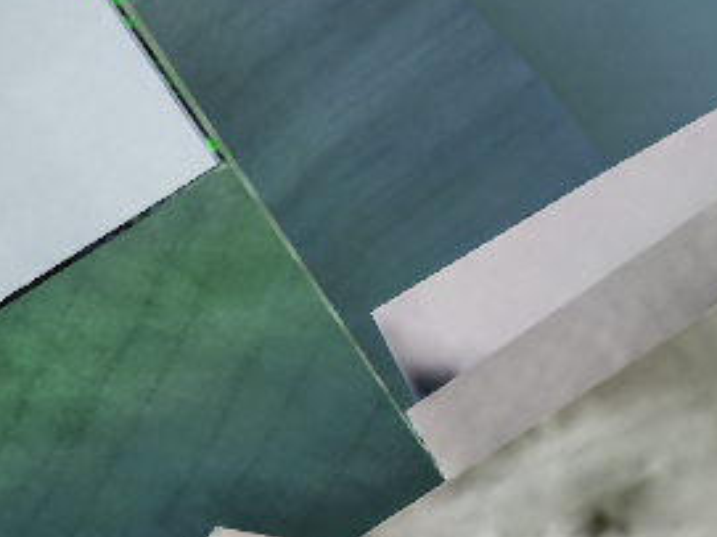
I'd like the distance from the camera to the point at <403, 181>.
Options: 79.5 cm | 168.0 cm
79.5 cm

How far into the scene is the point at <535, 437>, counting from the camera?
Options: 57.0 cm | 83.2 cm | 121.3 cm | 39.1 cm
57.0 cm

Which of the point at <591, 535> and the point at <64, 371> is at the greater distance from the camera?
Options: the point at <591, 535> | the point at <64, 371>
the point at <64, 371>

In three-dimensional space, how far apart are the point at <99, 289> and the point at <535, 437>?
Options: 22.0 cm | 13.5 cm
13.5 cm

